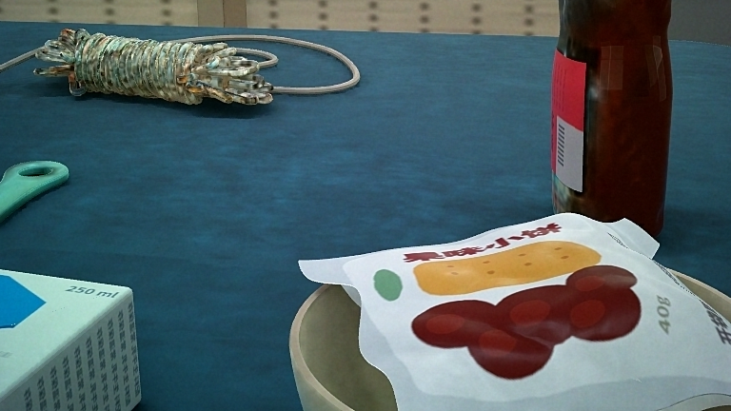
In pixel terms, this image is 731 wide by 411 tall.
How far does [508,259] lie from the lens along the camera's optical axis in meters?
0.273

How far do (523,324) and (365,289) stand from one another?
0.047 m

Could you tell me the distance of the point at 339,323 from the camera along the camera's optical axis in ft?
0.964

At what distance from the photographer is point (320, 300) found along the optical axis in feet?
0.935

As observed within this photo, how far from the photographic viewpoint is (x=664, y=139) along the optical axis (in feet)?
1.470

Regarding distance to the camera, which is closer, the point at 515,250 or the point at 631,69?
the point at 515,250

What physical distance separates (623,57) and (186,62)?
0.315 metres

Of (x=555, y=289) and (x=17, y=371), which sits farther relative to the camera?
(x=17, y=371)

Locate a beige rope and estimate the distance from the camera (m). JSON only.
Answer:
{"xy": [285, 90], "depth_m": 0.707}

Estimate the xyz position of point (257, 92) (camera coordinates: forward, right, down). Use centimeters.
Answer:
(66.9, -6.7, -7.0)

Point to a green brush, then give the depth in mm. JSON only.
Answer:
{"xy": [22, 185], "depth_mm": 523}

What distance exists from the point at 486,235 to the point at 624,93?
0.166m

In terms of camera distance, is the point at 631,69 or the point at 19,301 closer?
the point at 19,301

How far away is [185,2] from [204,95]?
1.814 feet

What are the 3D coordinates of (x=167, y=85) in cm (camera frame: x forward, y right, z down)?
(67.4, -12.3, -7.5)

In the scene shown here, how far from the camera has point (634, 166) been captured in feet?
1.466

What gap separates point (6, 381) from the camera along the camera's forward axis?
27.4 cm

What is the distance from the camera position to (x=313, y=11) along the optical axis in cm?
118.1

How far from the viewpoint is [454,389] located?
0.226m
